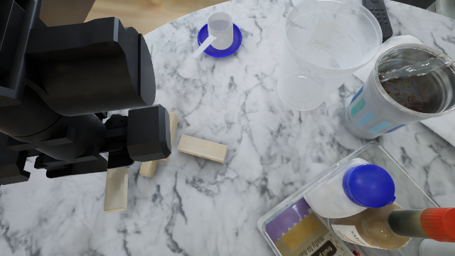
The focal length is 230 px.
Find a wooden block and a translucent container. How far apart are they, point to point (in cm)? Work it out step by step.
Wooden block: at (119, 202), depth ≈ 29.7 cm
Translucent container: at (309, 76), depth ≈ 28.4 cm
Offset in the image plane ≈ 29.0 cm
Depth offset = 29.7 - 28.4 = 1.3 cm
Straight-line distance = sqrt(offset in the image plane^2 + depth offset^2) = sqrt(29.0^2 + 1.3^2) = 29.0 cm
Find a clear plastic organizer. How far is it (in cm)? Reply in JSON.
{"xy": [410, 194], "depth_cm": 23.3}
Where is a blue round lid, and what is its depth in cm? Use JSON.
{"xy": [237, 43], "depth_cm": 44.1}
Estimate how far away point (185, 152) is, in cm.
36.4
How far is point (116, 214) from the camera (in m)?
0.34
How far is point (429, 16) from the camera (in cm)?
45.3
